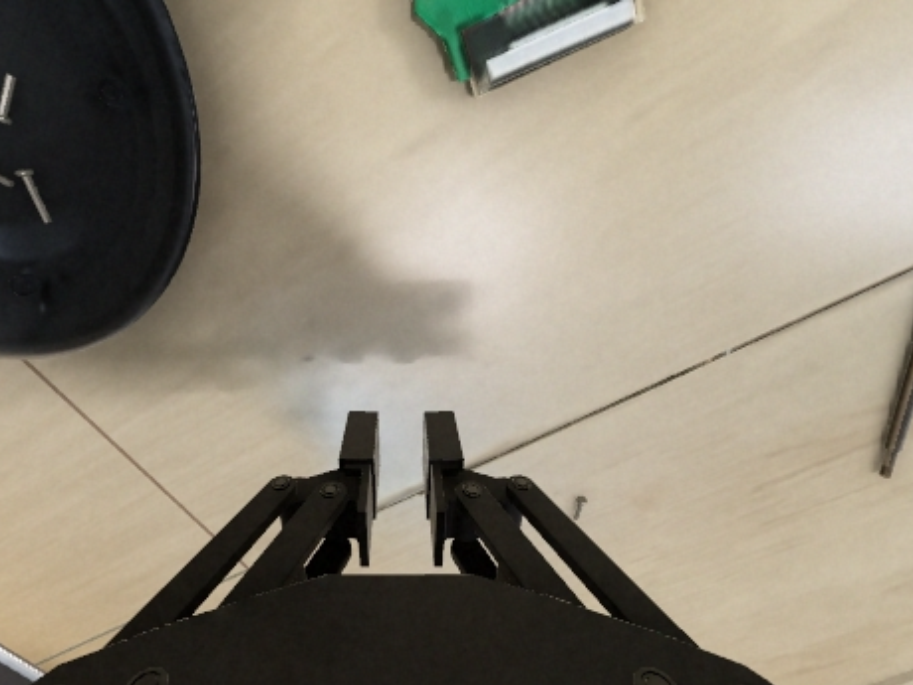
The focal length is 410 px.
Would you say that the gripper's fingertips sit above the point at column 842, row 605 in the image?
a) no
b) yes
b
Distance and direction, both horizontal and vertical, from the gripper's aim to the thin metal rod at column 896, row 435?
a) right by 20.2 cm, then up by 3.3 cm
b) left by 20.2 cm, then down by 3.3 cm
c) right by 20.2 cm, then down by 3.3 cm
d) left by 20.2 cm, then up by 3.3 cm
c
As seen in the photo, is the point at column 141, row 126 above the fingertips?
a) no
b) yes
b
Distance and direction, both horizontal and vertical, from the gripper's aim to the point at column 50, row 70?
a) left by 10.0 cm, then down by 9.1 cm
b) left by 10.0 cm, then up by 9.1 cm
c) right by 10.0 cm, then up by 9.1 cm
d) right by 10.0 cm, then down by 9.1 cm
b
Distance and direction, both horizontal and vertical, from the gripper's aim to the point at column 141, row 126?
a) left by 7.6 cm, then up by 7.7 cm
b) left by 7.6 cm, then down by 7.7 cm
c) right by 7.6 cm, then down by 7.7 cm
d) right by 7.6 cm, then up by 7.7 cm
a
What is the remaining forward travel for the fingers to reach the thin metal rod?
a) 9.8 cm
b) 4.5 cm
b
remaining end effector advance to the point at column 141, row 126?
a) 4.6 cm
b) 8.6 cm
a
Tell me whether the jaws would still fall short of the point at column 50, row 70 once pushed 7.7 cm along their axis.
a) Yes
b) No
b
